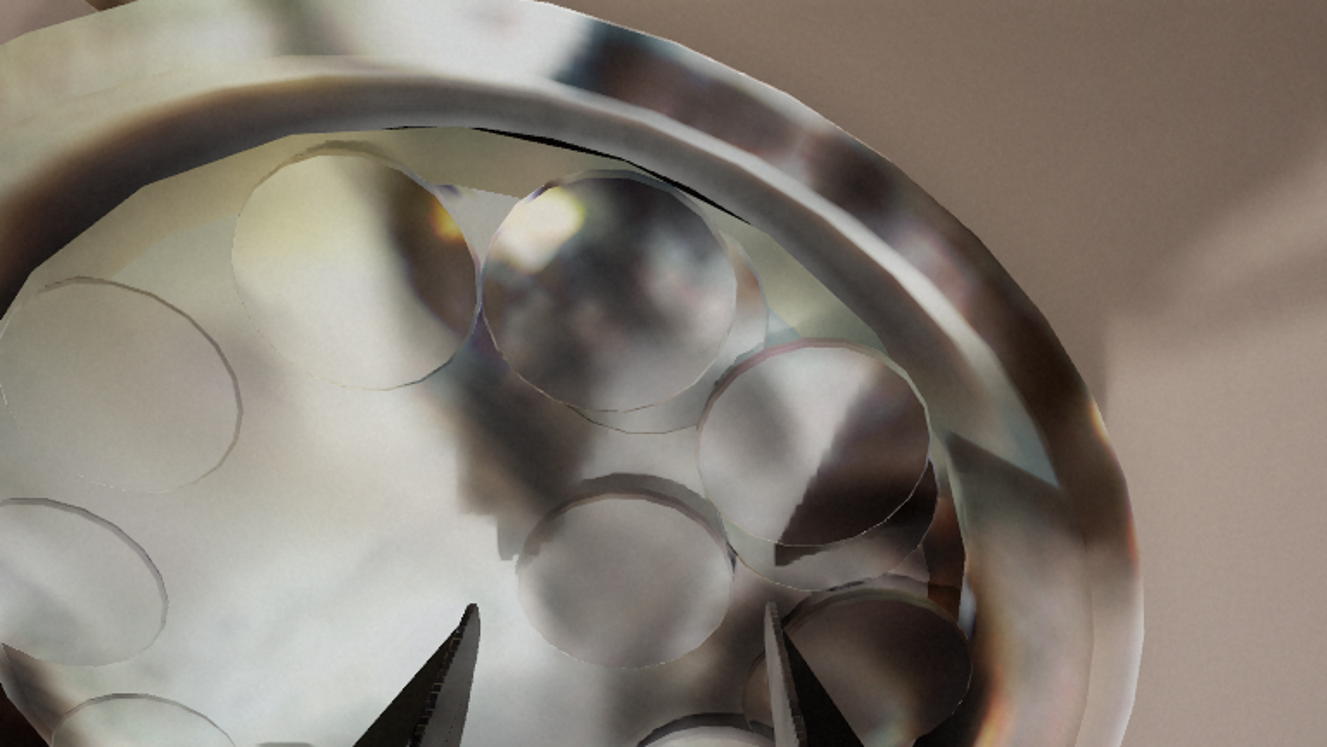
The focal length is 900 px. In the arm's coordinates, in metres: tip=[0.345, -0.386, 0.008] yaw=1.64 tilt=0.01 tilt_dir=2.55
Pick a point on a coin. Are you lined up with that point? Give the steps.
Coin: at (619, 566)
Spot straight below the gripper: (623, 585)
Offset right in the image: about -0.001 m
Offset up in the image: about 0.003 m
Image right, in the arm's axes = (cos(yaw), sin(yaw)) = (cos(1.64), sin(1.64)) = (-0.069, 0.998)
Image up, in the arm's axes = (-sin(yaw), cos(yaw)) = (-0.998, -0.069)
Move = offset right * image right + offset up * image up = -0.001 * (-0.069, 0.998) + 0.003 * (-0.998, -0.069) = (-0.003, -0.001) m
New position = tip + move = (0.345, -0.386) + (-0.003, -0.001) = (0.342, -0.387) m
Distance to move = sqrt((-0.003)^2 + (-0.001)^2) = 0.003 m
Lined up (within 0.02 m)? 0.003 < 0.02, so yes
